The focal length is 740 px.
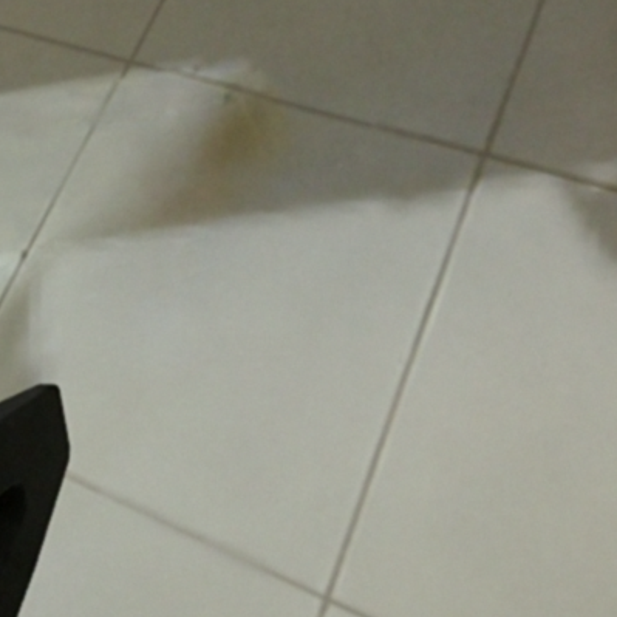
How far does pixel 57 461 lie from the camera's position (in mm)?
118

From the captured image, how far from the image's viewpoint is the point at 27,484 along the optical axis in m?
0.108

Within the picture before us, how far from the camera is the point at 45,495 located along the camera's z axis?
0.373ft

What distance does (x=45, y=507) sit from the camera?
0.114 metres
